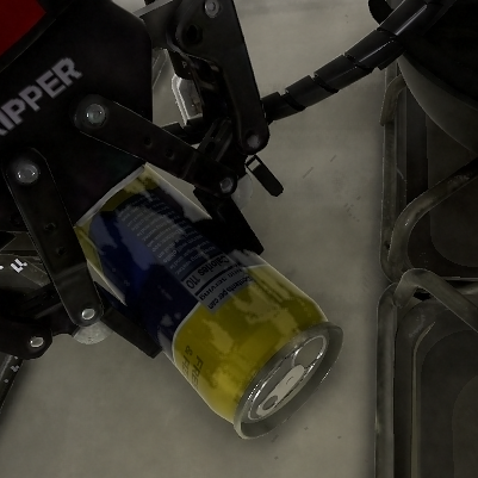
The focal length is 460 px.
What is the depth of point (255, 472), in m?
0.182
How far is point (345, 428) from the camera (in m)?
0.185
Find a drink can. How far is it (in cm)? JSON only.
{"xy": [216, 296], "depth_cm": 16.5}
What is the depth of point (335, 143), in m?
0.281
